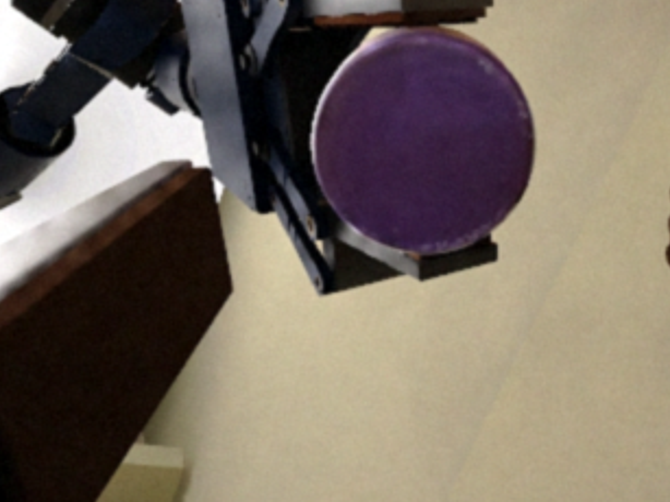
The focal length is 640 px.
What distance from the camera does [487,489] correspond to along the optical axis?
739 mm

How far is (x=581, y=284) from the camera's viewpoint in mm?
678

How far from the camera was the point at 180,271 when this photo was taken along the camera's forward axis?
0.08 metres

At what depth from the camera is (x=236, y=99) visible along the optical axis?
0.764 feet

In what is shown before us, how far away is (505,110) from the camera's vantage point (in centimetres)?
12.6

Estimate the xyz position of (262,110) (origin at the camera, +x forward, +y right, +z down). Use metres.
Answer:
(0.233, -0.023, -0.050)

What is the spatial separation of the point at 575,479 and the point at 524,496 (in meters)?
0.08

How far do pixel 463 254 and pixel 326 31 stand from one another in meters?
0.10

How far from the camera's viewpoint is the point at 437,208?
13.5 cm

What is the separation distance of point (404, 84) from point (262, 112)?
0.12 metres

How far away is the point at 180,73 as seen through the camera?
0.32 metres

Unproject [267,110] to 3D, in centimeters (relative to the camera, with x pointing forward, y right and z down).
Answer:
(23.3, -2.2, -5.0)

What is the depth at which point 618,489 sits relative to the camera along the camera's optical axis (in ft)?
1.82
